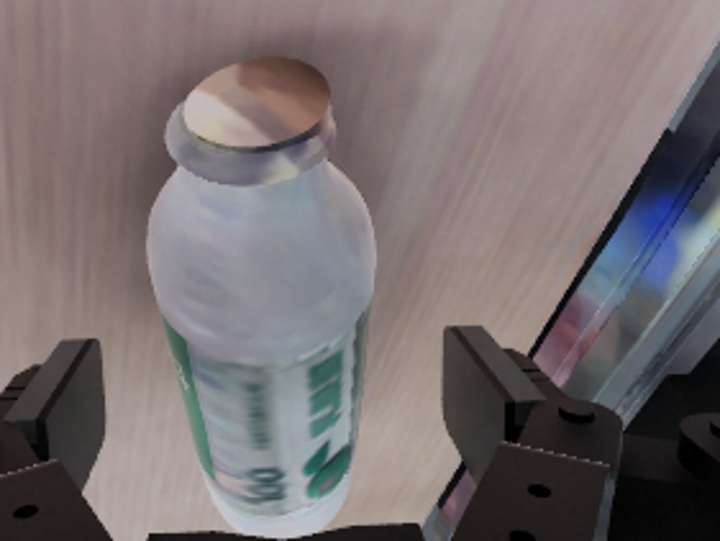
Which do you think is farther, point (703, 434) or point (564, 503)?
point (703, 434)

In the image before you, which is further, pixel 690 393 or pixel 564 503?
pixel 690 393

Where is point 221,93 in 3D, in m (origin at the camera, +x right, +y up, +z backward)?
(-0.023, 0.029, -0.115)

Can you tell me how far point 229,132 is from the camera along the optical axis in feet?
0.353

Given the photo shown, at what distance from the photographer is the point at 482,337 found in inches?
5.69

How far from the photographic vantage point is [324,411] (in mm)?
145

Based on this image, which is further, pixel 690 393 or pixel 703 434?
pixel 690 393

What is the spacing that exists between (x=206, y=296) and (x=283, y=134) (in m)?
0.030

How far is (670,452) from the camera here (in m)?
0.113

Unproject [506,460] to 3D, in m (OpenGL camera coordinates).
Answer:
(0.016, -0.021, -0.090)

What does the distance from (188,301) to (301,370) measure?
0.024m

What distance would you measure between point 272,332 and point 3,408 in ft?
0.154

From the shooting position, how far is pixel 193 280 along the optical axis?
0.118m

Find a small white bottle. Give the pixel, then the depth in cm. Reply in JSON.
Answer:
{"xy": [293, 355], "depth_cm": 12.7}

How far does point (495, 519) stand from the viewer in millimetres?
79

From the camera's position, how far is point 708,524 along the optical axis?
0.106 metres

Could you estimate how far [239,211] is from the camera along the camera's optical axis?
112 millimetres

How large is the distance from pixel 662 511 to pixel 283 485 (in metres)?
0.079
